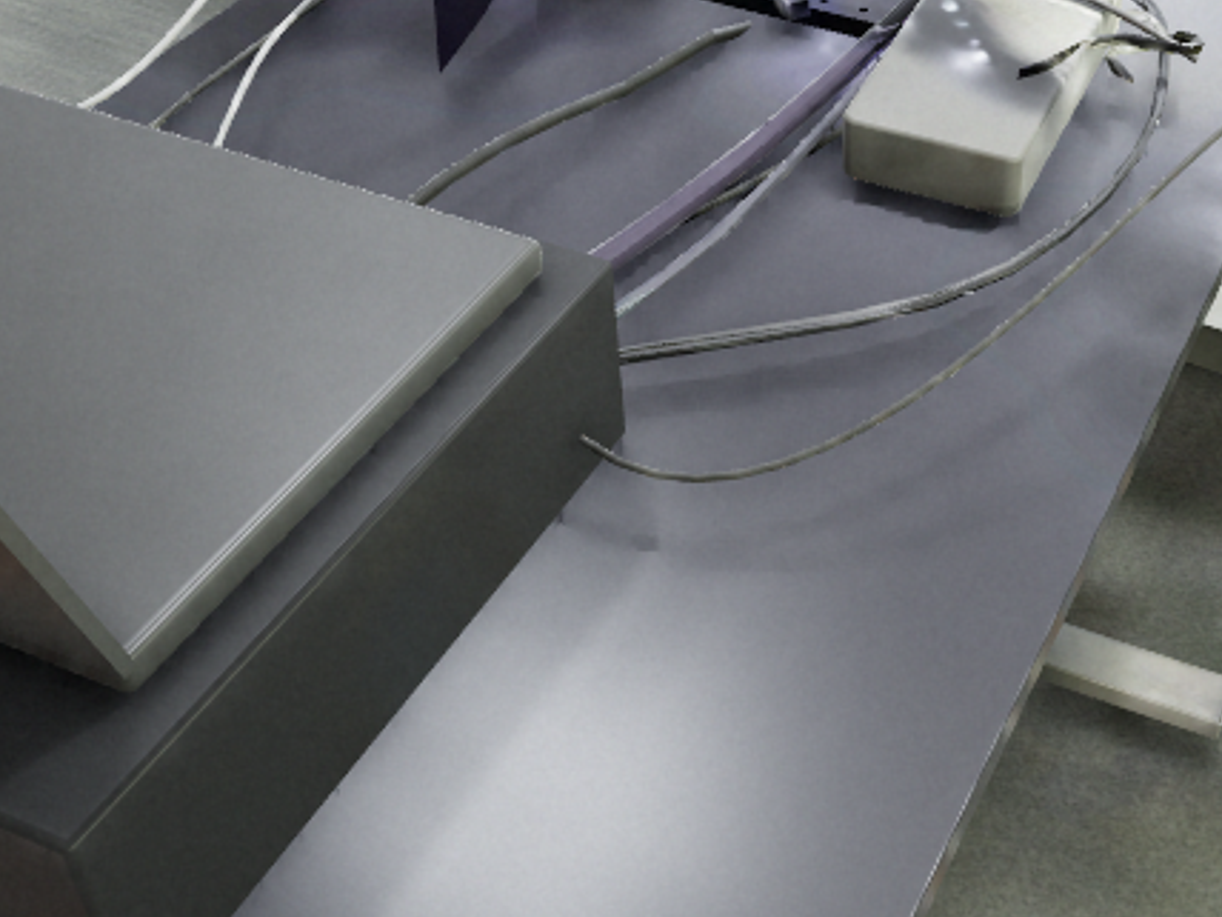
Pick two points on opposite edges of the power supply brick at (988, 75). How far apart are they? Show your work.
Actual size ≈ 10.2 cm
Opposite edges: (902, 27), (1068, 119)
Size in the image = √((1068 - 902)² + (119 - 27)²) = 190 px
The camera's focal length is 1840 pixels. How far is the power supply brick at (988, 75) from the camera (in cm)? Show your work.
Depth = focal length · actual size / size in the image = 1840 · 10.2 / 190 = 98.8 cm
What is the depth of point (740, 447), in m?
0.797
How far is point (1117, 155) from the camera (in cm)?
98.5
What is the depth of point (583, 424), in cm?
75.4
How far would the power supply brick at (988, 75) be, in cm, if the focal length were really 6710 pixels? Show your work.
Depth = focal length · actual size / size in the image = 6710 · 10.2 / 190 = 360.2 cm
